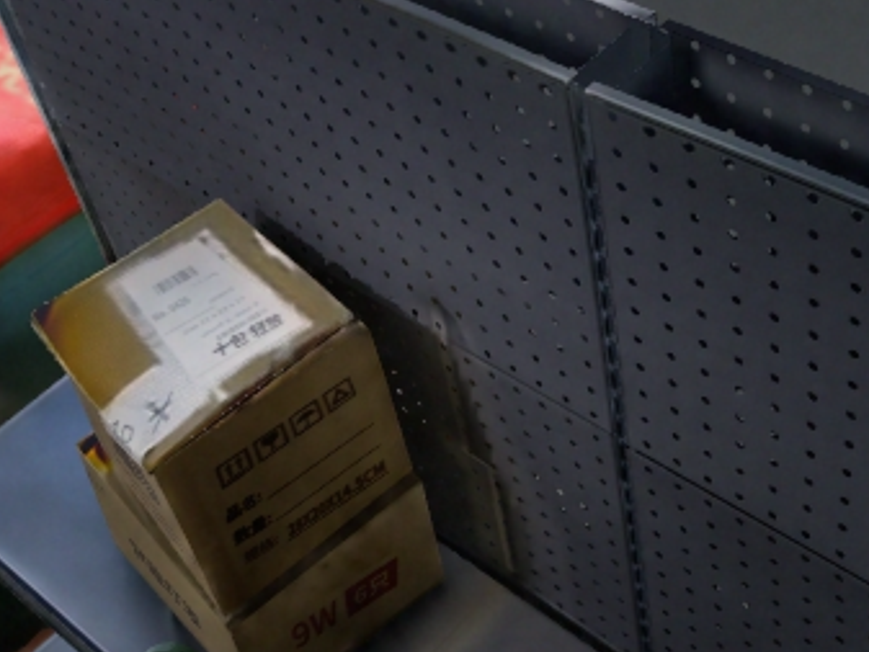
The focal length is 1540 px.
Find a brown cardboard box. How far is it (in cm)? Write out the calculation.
Position in the image: (205, 380)
Edge pixels: (135, 250), (337, 530)
Size in pixels = √((337 − 135)² + (530 − 250)²) = 345 px
True size ≈ 26.7 cm
Distance from the camera = focal length × true size ÷ size in pixels = 1540 × 26.7 ÷ 345 = 119.2 cm
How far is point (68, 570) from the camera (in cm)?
142.7
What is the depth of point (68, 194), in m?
2.27
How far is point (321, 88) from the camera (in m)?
1.05
